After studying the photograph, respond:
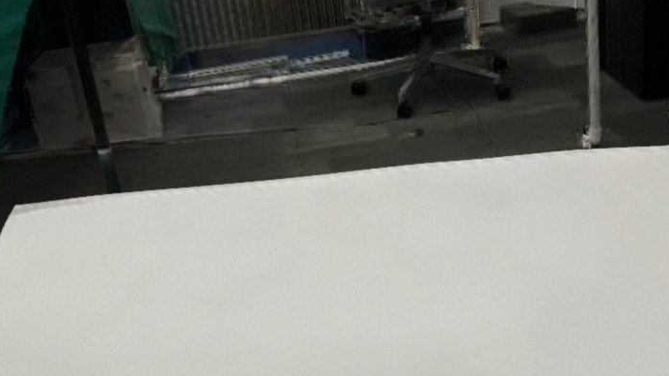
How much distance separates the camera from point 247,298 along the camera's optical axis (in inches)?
19.16

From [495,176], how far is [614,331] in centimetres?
18.3

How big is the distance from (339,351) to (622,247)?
0.176 m

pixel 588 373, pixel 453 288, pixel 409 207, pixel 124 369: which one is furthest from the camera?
pixel 409 207

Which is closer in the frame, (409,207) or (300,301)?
(300,301)

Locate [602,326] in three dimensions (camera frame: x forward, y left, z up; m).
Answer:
(0.417, -0.131, -0.068)

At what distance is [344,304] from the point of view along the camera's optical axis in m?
0.467

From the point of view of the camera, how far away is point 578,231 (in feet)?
1.657

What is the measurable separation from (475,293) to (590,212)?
11.0 cm

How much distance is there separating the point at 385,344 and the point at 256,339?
0.069 metres

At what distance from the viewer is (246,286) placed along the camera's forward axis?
0.499 m

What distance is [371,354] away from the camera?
42.1 cm

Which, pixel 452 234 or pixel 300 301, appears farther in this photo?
pixel 452 234

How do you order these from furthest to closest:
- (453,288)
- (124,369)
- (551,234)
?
(551,234)
(453,288)
(124,369)

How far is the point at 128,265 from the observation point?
0.544 metres

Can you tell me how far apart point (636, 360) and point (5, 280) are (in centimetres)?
38.4

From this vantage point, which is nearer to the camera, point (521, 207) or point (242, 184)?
point (521, 207)

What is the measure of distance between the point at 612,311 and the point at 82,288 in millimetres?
309

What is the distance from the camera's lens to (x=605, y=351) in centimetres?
39.9

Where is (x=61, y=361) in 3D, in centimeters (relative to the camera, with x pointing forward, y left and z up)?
(45.3, 14.6, -9.2)

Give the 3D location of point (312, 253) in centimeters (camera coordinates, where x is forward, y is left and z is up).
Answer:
(52.4, 1.3, -4.0)

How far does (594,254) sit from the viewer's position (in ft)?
1.574

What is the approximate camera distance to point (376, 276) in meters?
0.490
